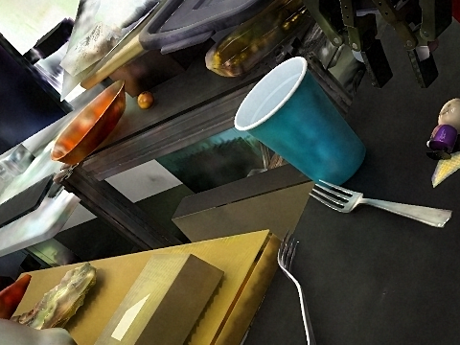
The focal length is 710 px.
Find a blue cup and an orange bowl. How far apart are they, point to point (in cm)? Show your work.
Blue cup: pixel (295, 115), depth ≈ 67.0 cm
Orange bowl: pixel (110, 100), depth ≈ 130.1 cm
Offset across the image ≈ 34.5 cm
Depth offset = 130.1 - 67.0 = 63.1 cm
Total distance = sqrt(offset across the image^2 + depth offset^2) = sqrt(34.5^2 + 63.1^2) = 71.9 cm
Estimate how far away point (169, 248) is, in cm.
86.9
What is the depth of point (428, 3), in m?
0.522
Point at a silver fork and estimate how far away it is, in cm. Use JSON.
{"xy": [420, 215], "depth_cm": 59.1}
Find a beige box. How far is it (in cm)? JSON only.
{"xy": [172, 309], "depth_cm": 67.6}
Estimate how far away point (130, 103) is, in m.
1.292
